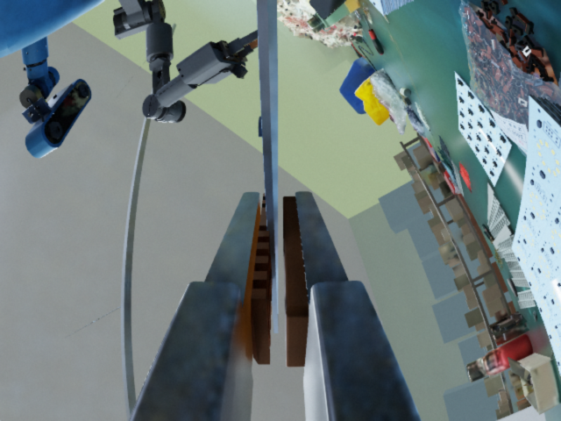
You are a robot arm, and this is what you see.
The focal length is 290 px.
ok so the red flask seen at (517, 349) and the panel seen at (268, 75), which one is further away from the camera in this shot -> The red flask.
What's the depth of the open carton seen at (533, 377) in this frame? -> 424 millimetres.
Compare the spot at pixel (268, 119) with the white populated circuit board seen at (470, 124): which one is closer to the camera? -> The spot at pixel (268, 119).
Tell me the distance from the camera to the spot at pixel (387, 102). -> 1273 millimetres.
how far away is the spot at pixel (530, 139) from the camera in this shot -> 118 millimetres.
Who is nearer to the camera, the spot at pixel (254, 39) or the spot at pixel (157, 405)? -> The spot at pixel (157, 405).
